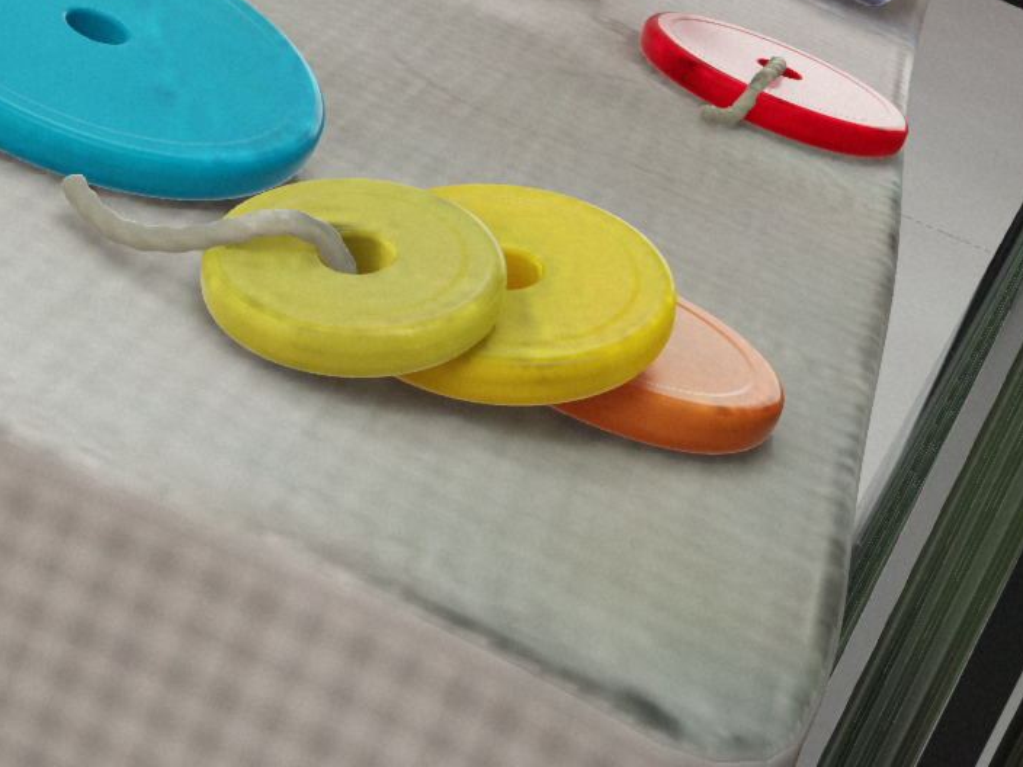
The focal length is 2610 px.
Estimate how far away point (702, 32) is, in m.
0.916
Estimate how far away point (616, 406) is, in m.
0.551
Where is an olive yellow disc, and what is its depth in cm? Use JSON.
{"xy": [358, 294], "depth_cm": 52.6}
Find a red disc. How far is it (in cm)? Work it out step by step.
Pixel: (794, 76)
Edge pixels: (639, 46), (906, 135)
Apparent size = √((906 - 639)² + (135 - 46)²) = 281 px
True size ≈ 9.5 cm
Distance = focal length · true size / apparent size = 2610 · 9.5 / 281 = 88.2 cm
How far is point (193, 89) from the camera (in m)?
0.615
